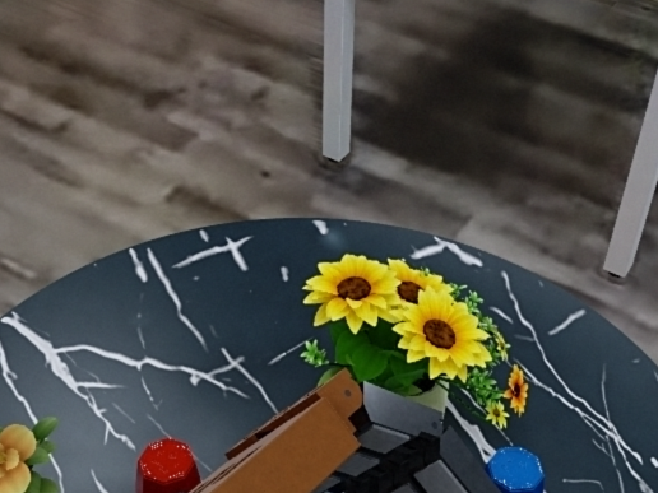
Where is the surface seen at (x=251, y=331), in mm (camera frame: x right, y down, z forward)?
(-83, 92, 1162)

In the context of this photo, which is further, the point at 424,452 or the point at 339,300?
the point at 339,300

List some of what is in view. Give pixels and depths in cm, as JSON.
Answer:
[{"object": "flower pot", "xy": [402, 343], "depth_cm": 95.4}]

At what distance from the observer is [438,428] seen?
685mm

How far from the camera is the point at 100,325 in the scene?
1.161m

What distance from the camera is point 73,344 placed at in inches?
44.83

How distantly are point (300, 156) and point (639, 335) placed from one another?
0.895 m

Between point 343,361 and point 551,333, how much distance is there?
0.290 m

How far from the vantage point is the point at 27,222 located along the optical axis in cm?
236.9

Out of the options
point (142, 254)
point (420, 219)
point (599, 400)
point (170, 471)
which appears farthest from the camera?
point (420, 219)

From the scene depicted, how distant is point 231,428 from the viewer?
106.2cm

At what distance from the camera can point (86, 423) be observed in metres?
1.061

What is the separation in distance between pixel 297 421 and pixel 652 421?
592 millimetres

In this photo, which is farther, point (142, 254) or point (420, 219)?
point (420, 219)

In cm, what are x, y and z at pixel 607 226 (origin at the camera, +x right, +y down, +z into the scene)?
(62.4, -4.6, 242.8)

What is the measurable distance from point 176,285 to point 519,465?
453mm

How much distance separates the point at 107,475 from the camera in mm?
1015

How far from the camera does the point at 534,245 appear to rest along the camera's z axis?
2370mm
